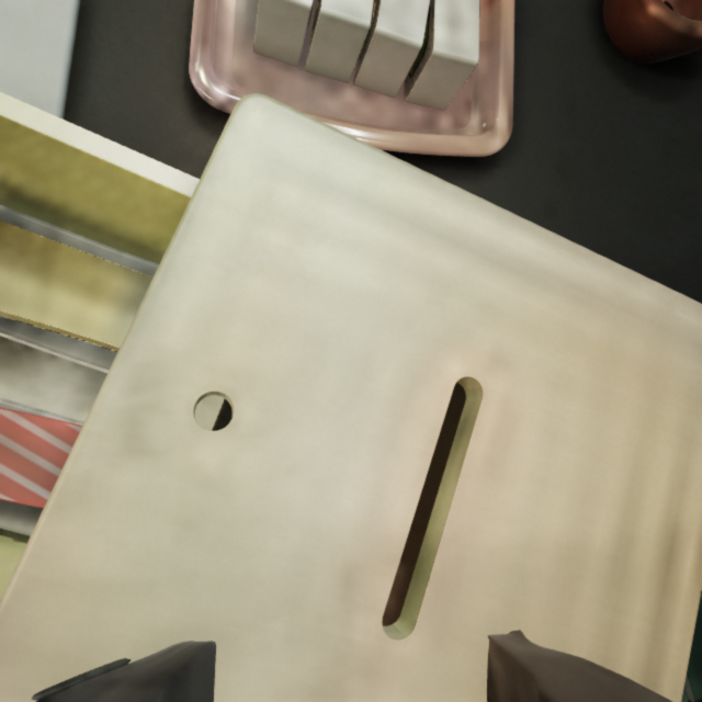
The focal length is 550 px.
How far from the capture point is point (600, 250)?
0.918 feet

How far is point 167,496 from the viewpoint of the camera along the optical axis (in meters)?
0.11

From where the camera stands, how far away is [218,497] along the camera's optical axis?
0.370 feet

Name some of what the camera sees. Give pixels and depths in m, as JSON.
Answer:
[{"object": "white block", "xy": [344, 33], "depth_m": 0.223}]

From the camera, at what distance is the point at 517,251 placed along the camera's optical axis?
0.458 feet

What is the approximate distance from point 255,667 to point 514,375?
0.280ft

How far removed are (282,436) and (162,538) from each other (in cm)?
3.1

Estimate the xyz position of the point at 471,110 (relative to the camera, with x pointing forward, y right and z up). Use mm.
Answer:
(270, 59, 118)

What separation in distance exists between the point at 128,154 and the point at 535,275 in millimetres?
105

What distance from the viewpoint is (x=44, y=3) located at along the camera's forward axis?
224 mm

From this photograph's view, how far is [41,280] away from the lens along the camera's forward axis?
166 mm

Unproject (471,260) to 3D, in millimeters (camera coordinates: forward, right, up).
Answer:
(136, 30, 22)

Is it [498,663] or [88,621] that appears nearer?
[498,663]

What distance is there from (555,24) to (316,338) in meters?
0.27

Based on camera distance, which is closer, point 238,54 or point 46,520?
point 46,520

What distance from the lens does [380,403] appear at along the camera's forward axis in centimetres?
12.4

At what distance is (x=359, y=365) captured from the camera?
125 mm

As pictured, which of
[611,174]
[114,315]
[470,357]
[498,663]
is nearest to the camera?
[498,663]
